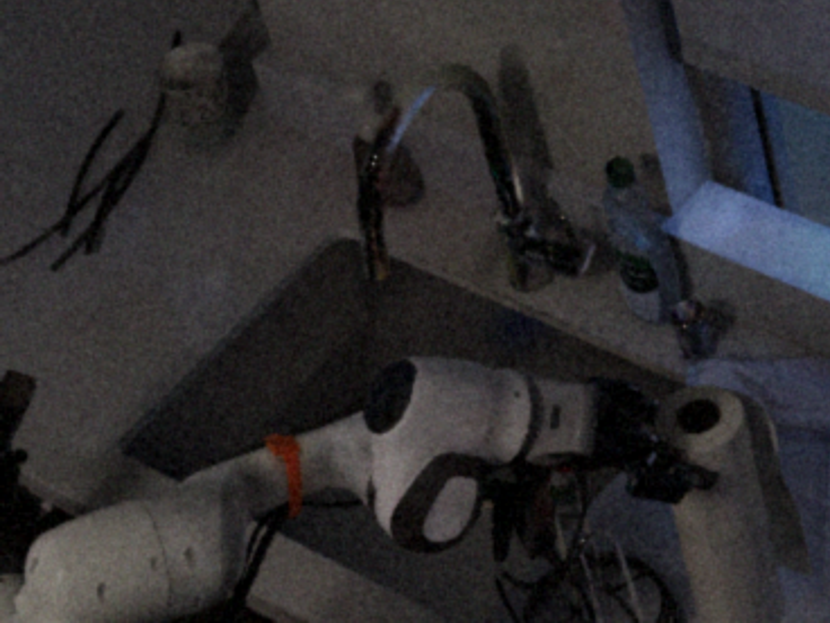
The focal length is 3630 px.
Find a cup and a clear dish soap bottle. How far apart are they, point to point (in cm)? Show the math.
Cup: pixel (197, 73), depth ≈ 450.2 cm
Clear dish soap bottle: pixel (652, 299), depth ≈ 409.6 cm
Gap in the image plane ≈ 62.3 cm
Depth gap = 450.2 - 409.6 = 40.6 cm
Total distance = √(gap in the image plane² + depth gap²) = √(62.3² + 40.6²) = 74.4 cm
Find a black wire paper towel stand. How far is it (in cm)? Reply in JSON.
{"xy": [628, 563], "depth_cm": 387.0}
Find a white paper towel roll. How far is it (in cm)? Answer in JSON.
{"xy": [734, 515], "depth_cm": 341.9}
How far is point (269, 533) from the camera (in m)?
3.31
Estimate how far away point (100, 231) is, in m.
4.44
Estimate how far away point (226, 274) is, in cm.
433.8
